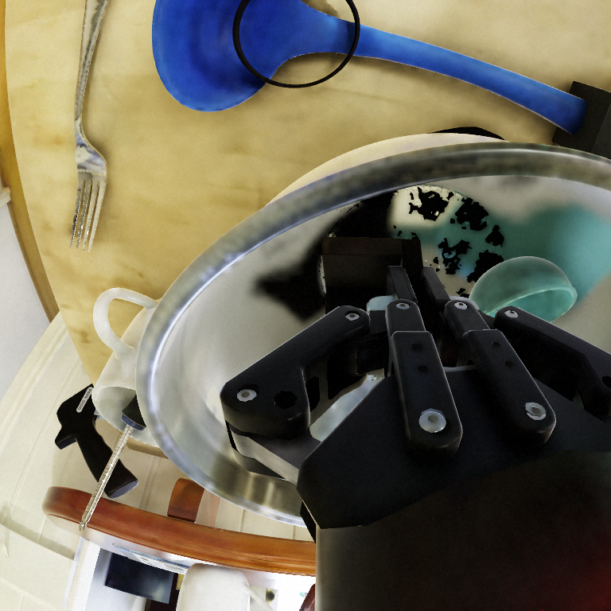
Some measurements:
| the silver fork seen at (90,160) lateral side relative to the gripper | left |
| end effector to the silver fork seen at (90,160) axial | 6 cm |
